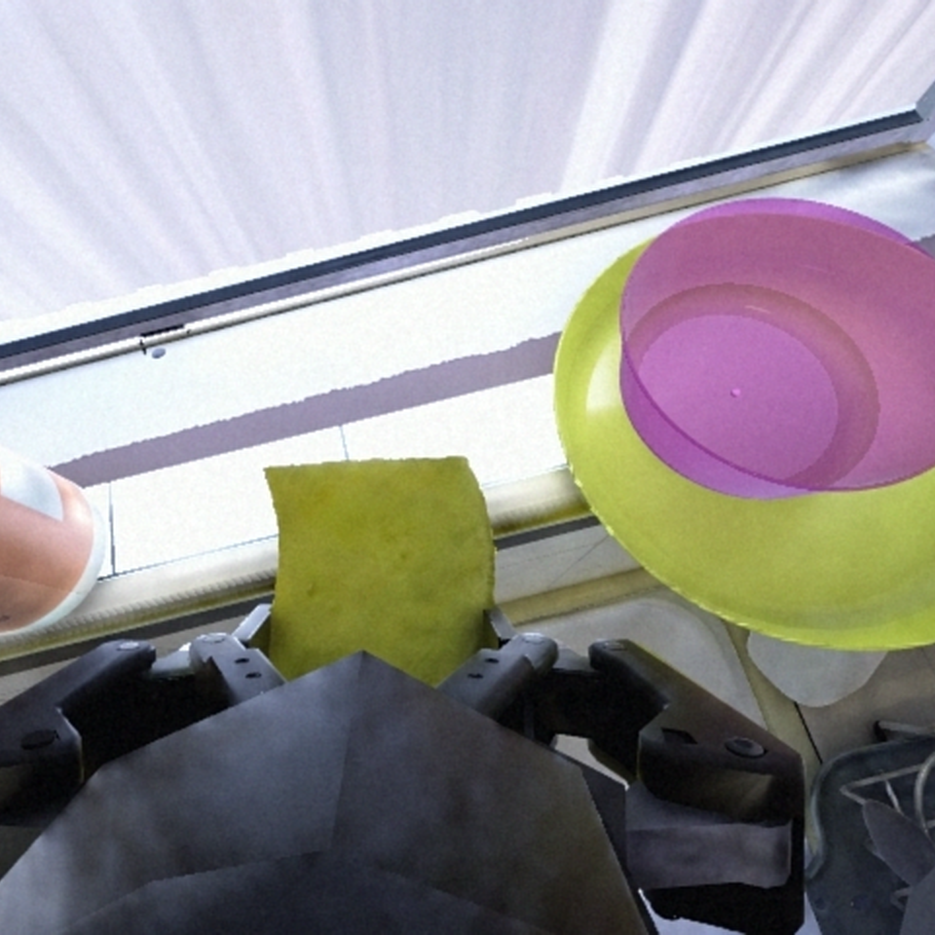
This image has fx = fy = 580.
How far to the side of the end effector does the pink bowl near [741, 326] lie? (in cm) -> 15.8 cm to the right.
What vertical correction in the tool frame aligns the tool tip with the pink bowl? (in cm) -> 11.6 cm up.
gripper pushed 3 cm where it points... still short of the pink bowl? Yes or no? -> Yes.
